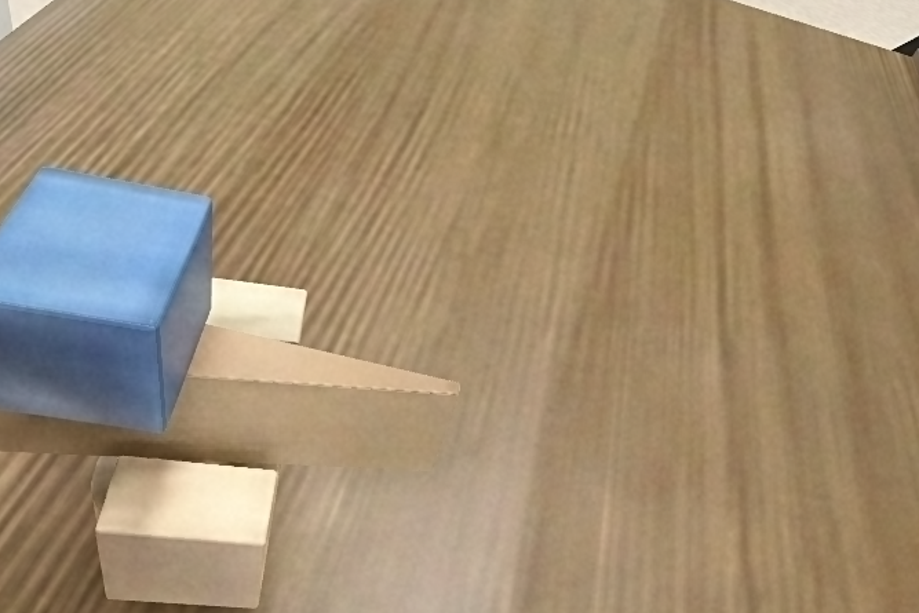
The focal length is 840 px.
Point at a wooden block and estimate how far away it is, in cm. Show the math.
Pixel: (142, 542)
Endpoints: (96, 525), (269, 536)
Span in the image = √((269 − 96)² + (536 − 525)²) = 173 px
Physical span ≈ 2.9 cm
Depth = focal length × physical span / span in the image = 840 × 2.9 / 173 = 14.1 cm
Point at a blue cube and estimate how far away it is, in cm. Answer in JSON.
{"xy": [97, 334], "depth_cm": 12.3}
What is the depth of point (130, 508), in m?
0.149
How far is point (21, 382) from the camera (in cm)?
13.3
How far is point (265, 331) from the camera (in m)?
0.183
